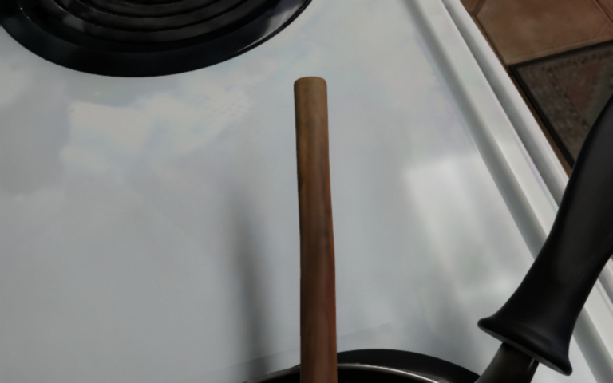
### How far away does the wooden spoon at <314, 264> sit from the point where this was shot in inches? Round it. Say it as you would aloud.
nine inches

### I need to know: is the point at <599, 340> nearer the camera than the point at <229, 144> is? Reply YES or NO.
YES

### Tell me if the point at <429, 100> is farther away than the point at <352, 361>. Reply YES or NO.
YES

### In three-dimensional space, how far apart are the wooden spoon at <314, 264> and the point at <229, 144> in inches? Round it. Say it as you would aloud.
five inches

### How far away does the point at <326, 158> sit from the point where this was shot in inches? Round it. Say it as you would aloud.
ten inches

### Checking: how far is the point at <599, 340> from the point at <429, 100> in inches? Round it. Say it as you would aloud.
six inches

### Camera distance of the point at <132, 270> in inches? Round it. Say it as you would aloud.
twelve inches

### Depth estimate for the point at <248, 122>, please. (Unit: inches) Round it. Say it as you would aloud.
fourteen inches

